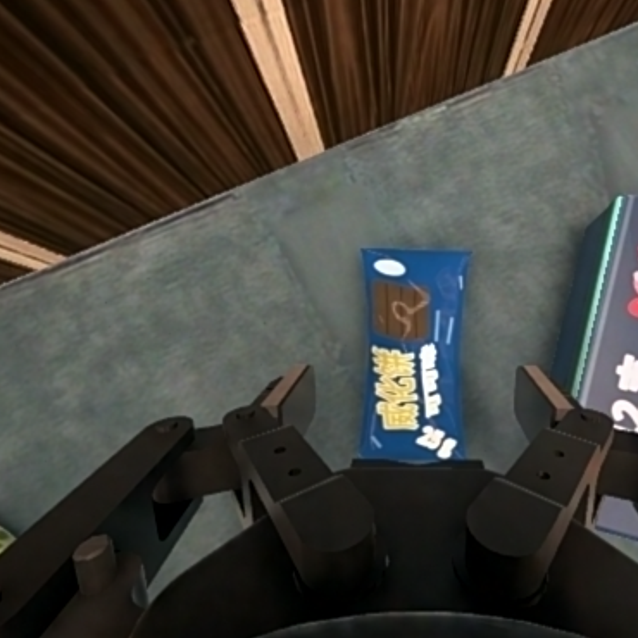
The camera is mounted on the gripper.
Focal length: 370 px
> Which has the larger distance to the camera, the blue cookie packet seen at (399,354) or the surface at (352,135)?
the surface at (352,135)
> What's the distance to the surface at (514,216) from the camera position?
0.197m
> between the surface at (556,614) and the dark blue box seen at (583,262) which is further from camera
the dark blue box seen at (583,262)
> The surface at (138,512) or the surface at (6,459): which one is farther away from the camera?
the surface at (6,459)
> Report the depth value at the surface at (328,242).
0.227m
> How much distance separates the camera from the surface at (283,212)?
0.239m
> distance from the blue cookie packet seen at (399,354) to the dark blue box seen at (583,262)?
0.118m
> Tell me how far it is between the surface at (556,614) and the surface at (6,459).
0.284m
